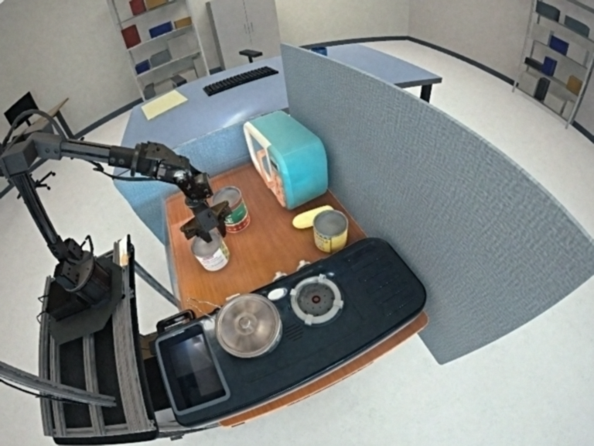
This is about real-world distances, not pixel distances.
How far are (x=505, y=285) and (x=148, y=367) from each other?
818mm

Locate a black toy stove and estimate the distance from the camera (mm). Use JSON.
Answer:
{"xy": [326, 300], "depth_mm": 400}

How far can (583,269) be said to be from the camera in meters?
0.126

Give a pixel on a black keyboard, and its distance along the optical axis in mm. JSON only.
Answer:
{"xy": [217, 88], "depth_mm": 1040}

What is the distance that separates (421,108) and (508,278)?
22.2 cm

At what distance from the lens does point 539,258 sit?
176 millimetres

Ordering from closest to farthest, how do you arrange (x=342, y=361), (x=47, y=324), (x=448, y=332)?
(x=342, y=361)
(x=448, y=332)
(x=47, y=324)

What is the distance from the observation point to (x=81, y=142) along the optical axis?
26.4 centimetres

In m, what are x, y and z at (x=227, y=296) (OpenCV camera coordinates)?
(-0.132, 0.139, 0.469)

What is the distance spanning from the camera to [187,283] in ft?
1.616

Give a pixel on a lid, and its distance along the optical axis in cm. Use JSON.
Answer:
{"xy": [246, 332], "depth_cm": 34.0}

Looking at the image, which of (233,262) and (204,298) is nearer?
(204,298)

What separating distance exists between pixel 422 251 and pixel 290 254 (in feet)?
0.832

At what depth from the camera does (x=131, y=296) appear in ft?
1.626

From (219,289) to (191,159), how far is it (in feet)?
1.206

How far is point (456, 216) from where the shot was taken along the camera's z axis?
0.914 feet

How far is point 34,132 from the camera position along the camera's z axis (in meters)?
0.219

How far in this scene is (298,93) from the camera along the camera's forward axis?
1.797 ft

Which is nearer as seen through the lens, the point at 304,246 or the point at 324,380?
the point at 324,380

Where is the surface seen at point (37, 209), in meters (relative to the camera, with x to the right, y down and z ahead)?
(-0.425, -0.022, 0.272)
